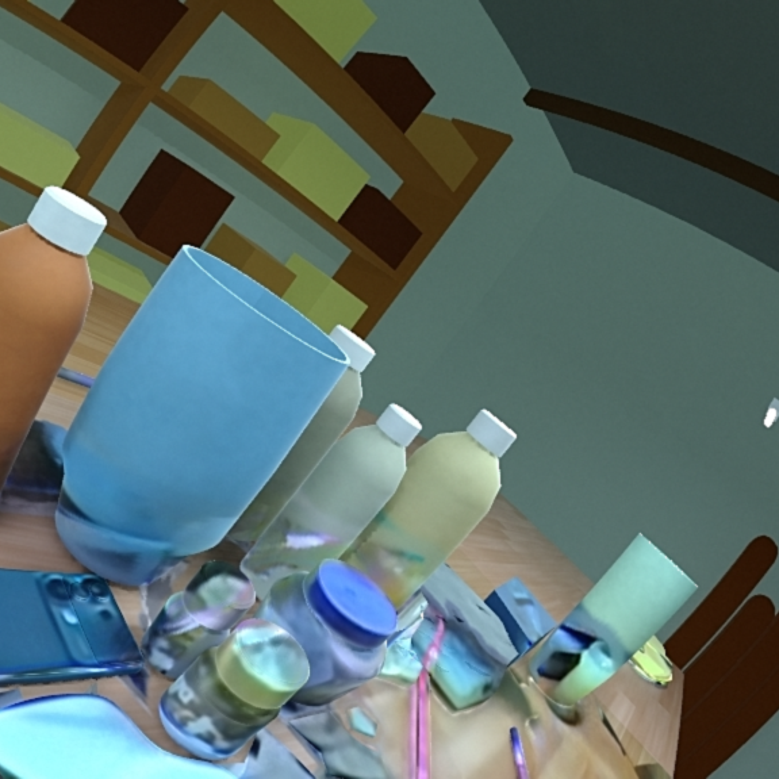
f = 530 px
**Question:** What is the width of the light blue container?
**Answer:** 12.4 cm

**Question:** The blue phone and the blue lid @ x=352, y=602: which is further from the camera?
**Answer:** the blue lid

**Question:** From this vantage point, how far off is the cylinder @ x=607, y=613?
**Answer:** 56.4 cm

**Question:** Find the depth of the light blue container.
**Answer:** 27.5 cm

